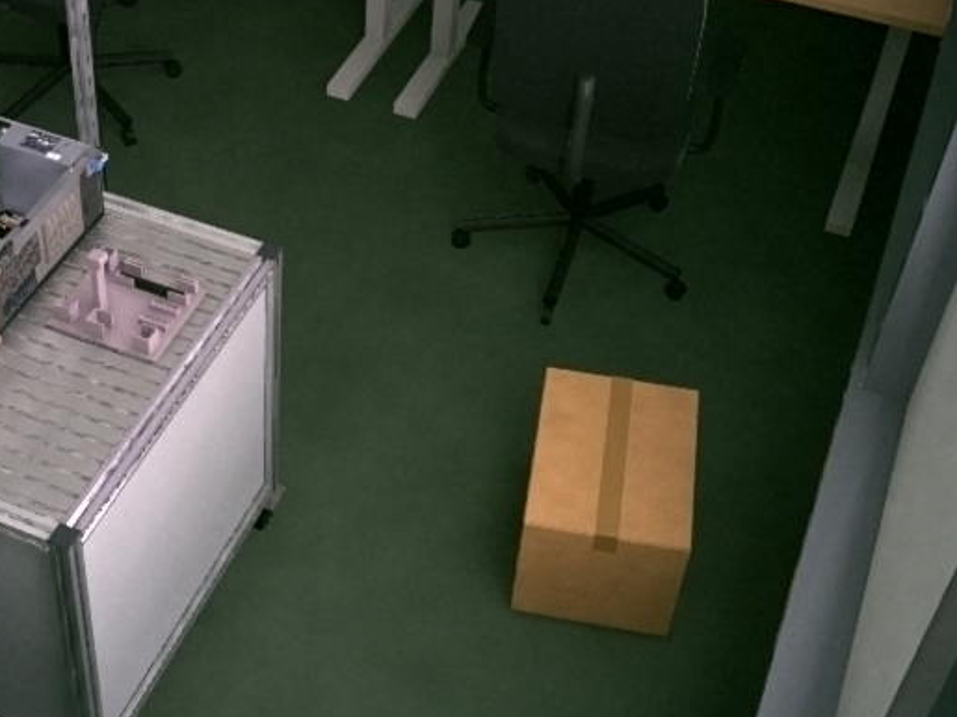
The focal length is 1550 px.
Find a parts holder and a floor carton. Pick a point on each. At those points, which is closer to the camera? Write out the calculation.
Parts holder: pixel (127, 318), depth ≈ 284.0 cm
Floor carton: pixel (610, 515), depth ≈ 319.5 cm
Comparison: 284.0 < 319.5
Closer to the camera: parts holder
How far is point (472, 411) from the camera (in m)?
3.812
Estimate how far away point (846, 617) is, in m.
2.276
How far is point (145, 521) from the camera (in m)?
2.812
